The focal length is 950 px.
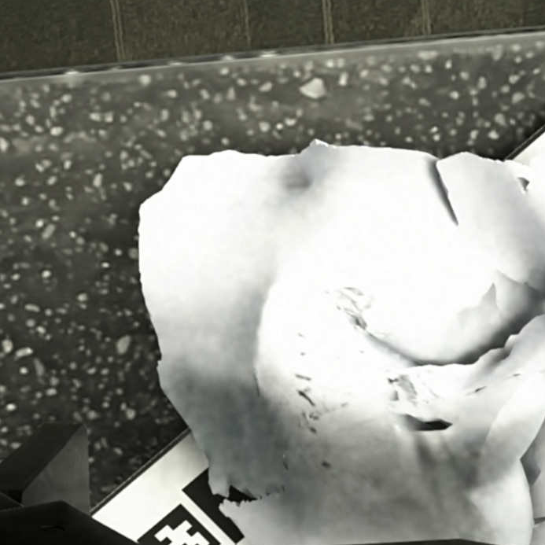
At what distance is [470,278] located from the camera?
0.605 ft

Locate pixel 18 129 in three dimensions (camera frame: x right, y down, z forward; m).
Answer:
(-0.059, -0.033, 0.224)

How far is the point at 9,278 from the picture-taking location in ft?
0.763

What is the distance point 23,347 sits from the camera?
237 millimetres

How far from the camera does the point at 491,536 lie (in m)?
0.178

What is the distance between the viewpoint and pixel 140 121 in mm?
224

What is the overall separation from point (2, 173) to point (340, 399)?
0.347ft

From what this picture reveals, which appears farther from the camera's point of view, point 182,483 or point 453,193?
point 182,483

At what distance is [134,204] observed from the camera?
0.229 metres

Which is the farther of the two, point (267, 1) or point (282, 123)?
point (267, 1)

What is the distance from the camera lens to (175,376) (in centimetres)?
20.7

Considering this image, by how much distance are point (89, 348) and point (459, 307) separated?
9.8 centimetres

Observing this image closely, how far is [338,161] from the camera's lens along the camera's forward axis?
0.181m

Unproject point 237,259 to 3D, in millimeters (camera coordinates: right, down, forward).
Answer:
(-7, -3, 184)

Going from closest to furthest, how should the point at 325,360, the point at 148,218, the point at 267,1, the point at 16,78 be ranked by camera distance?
1. the point at 325,360
2. the point at 148,218
3. the point at 16,78
4. the point at 267,1

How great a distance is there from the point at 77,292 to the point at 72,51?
87.5cm
